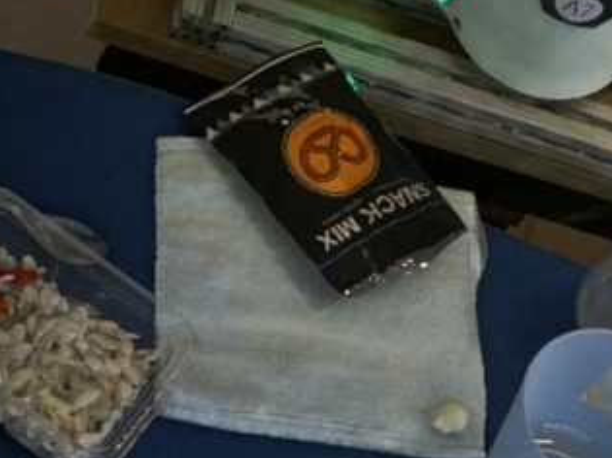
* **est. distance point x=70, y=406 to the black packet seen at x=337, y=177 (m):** 0.28
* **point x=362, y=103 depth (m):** 3.48
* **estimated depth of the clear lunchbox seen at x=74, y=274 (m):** 3.32
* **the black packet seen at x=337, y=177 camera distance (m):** 3.44
